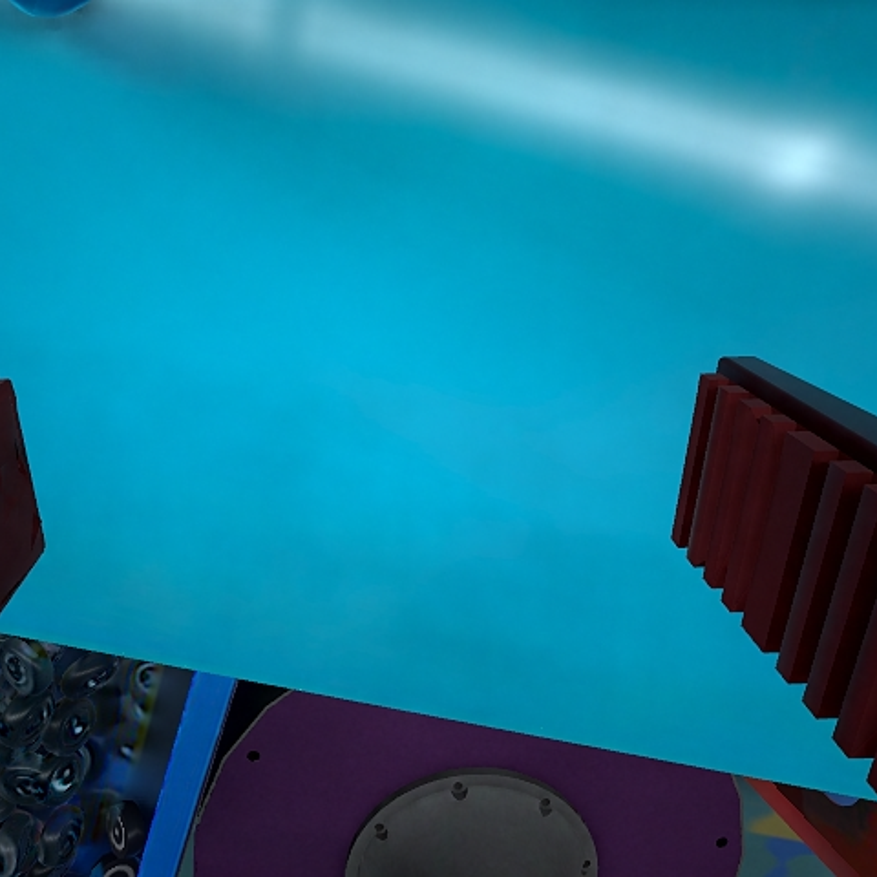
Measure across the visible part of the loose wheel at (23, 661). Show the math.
Real size: about 3.5 cm
Edge pixels: (2, 641), (48, 686)
Apparent size = sqrt((48 - 2)^2 + (686 - 641)^2) = 64 px
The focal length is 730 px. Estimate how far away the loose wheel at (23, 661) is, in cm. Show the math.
Distance = focal length * real size / apparent size = 730 * 3.5 / 64 = 39.9 cm
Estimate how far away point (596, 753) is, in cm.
70.3
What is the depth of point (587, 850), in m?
0.72
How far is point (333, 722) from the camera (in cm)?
68.6
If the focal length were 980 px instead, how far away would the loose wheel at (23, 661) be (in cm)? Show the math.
Distance = focal length * real size / apparent size = 980 * 3.5 / 64 = 53.6 cm
